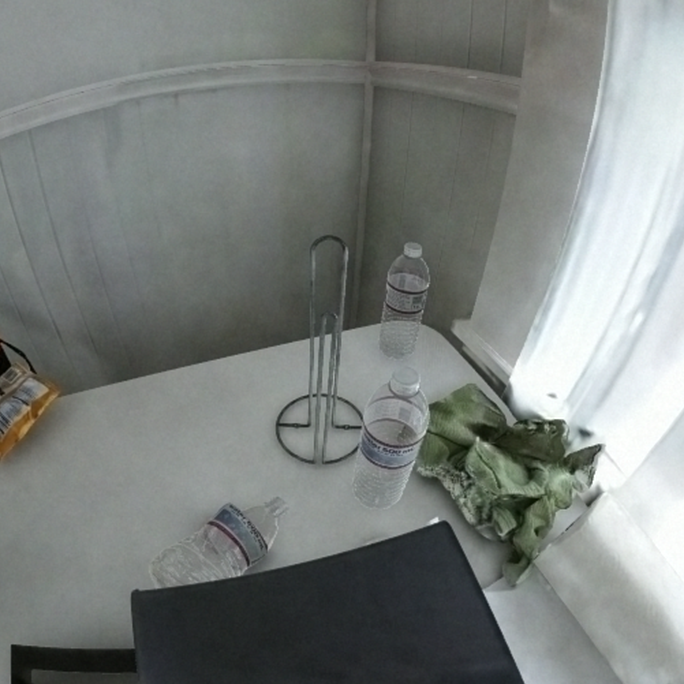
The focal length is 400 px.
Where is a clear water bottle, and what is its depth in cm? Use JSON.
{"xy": [387, 452], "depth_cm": 37.0}
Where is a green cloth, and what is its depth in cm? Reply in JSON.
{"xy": [527, 481], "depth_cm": 41.4}
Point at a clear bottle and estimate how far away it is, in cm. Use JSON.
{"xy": [198, 563], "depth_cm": 33.5}
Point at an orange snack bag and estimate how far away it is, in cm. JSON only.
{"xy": [8, 415], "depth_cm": 48.7}
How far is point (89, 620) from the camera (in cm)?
33.9
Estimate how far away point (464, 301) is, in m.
0.773
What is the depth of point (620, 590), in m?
0.253
